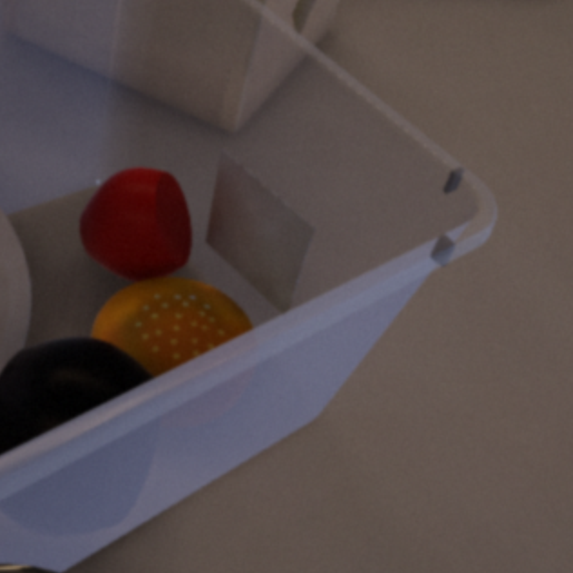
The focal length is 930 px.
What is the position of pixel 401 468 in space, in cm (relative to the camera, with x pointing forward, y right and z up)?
(35.0, 4.3, -6.7)

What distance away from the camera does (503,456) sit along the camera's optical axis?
36.4 cm

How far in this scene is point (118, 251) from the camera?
35.3cm

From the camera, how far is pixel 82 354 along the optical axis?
0.279 meters

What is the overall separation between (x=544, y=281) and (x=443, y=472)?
0.131 m

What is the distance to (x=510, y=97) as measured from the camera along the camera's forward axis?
55.6 cm

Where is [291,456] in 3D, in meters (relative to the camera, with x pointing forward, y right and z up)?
(0.343, 0.002, -0.061)

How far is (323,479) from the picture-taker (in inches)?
13.34

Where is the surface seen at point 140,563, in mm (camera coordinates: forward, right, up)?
(302, -46, -87)

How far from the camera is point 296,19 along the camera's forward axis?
501mm

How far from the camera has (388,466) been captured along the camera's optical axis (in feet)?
1.144

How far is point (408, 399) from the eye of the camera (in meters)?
0.373

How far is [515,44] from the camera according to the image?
605 mm
